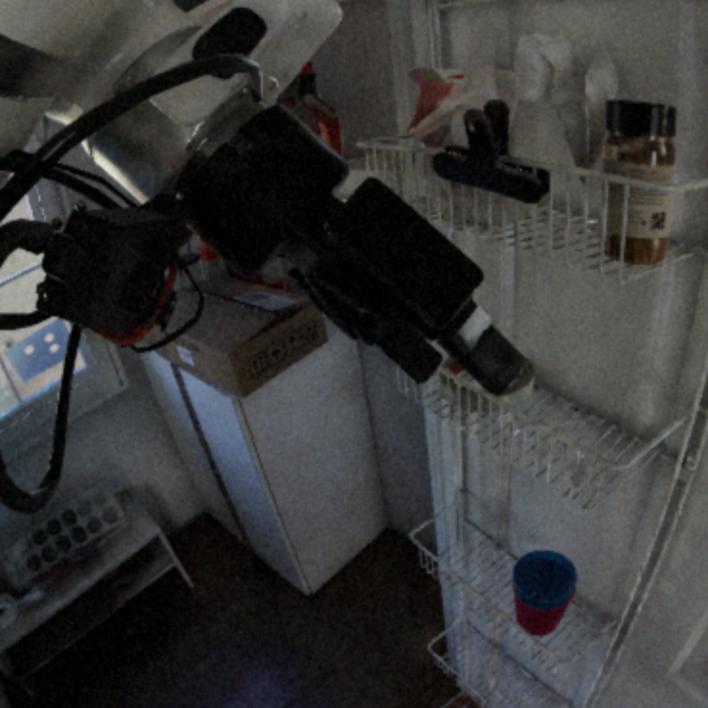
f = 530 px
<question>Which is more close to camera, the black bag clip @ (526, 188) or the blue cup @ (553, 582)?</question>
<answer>The black bag clip</answer>
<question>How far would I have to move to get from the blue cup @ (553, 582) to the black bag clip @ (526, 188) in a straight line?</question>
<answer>50.2 centimetres</answer>
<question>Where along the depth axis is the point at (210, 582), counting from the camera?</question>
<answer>162.9 centimetres</answer>
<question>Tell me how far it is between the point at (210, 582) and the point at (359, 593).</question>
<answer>52.3 centimetres</answer>
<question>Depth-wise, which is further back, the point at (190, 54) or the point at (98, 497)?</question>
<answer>The point at (98, 497)</answer>
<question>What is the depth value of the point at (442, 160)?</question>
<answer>33.5 centimetres</answer>
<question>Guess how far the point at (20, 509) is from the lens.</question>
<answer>10.5 centimetres</answer>
